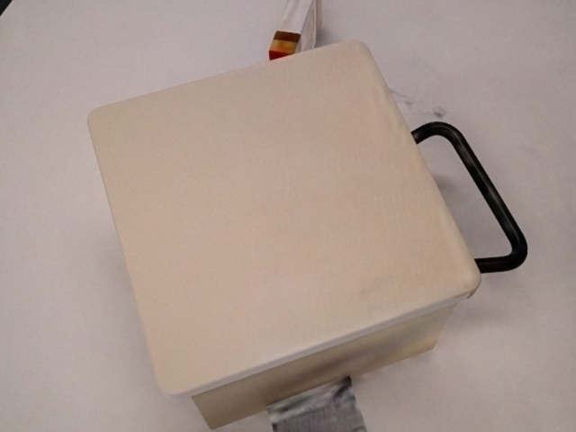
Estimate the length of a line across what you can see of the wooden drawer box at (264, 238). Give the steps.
Actual size ≈ 14.8 cm
Endpoints: (127, 276), (439, 190)
Apparent size = √((439 - 127)² + (276 - 190)²) = 324 px
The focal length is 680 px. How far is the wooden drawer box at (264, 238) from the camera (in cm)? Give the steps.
Distance from the camera = focal length · actual size / apparent size = 680 · 14.8 / 324 = 31.1 cm
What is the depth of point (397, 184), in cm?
32.1
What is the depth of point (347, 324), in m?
0.289
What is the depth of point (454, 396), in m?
0.378
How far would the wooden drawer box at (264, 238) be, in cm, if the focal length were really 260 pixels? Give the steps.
Distance from the camera = focal length · actual size / apparent size = 260 · 14.8 / 324 = 11.9 cm
